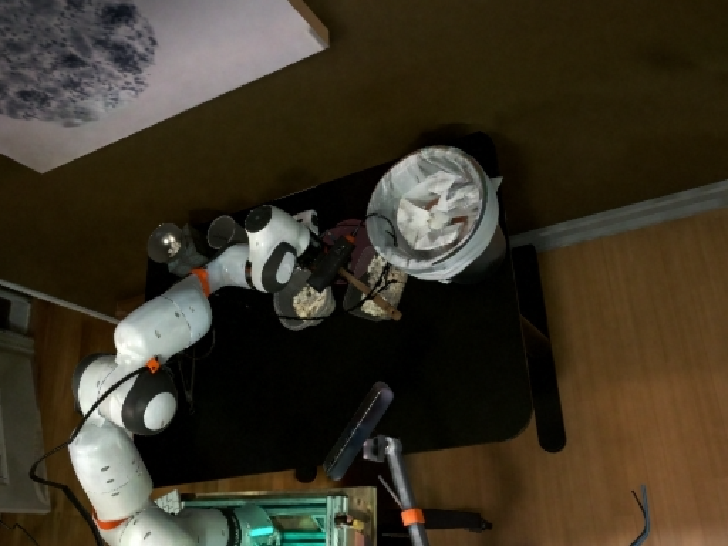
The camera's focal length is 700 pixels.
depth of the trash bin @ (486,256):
5.2 feet
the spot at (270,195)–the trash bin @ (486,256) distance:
2.6 feet
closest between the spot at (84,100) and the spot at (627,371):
The spot at (84,100)
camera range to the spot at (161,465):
6.5 feet
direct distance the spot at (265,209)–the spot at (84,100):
1.7 feet
